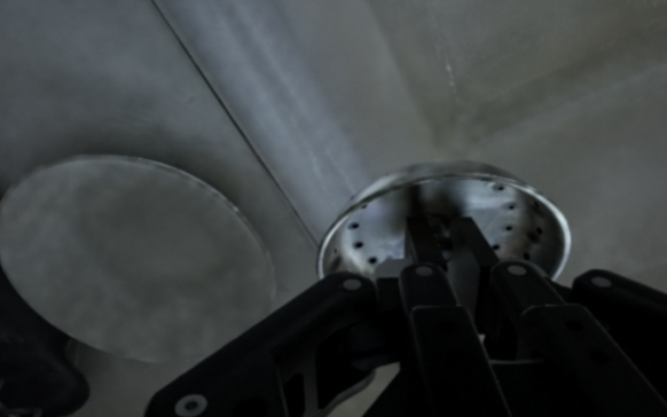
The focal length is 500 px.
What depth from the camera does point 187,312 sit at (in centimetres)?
30.1

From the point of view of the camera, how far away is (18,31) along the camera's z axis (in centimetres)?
22.2

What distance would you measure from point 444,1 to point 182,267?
0.266 metres

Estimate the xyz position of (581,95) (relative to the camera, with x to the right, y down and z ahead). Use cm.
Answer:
(19.9, -9.1, 40.0)

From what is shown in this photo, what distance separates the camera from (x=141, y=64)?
8.97 inches

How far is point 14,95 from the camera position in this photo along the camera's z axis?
0.787 feet

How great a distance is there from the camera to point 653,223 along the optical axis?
0.304 metres

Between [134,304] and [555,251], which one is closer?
[555,251]

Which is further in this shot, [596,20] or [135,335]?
[596,20]

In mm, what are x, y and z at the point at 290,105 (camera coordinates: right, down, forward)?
(-18, -44, 216)

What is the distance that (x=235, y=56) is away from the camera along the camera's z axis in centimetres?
20.5

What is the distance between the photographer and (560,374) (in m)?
0.086

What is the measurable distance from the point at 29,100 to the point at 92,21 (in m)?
0.054

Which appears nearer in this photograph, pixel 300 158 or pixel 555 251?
pixel 555 251

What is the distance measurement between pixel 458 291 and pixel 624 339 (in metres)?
0.047

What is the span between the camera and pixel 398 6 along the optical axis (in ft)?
1.207

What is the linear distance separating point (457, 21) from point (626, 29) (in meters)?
0.130
